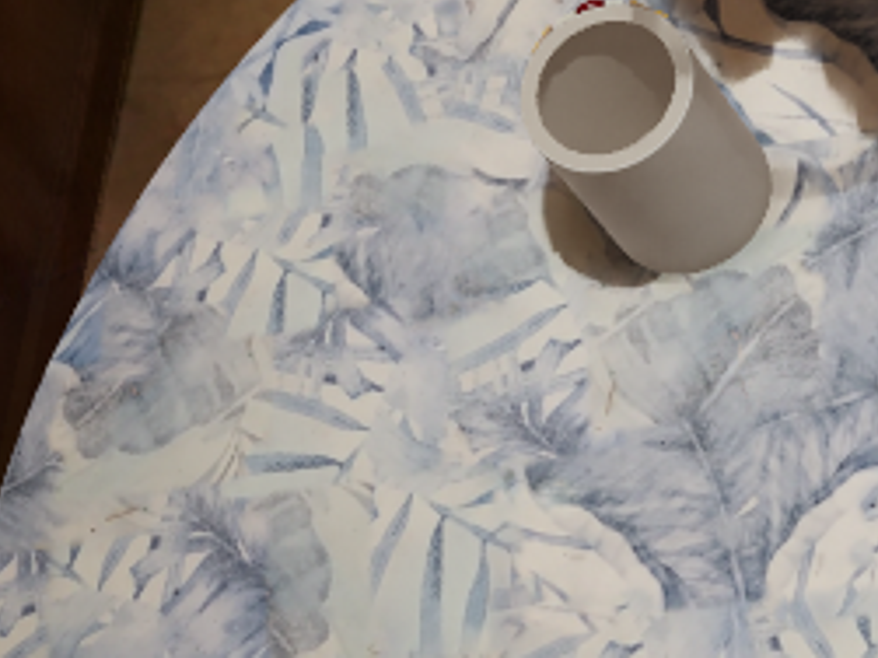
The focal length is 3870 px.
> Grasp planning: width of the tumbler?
Looks like 0.3 ft.
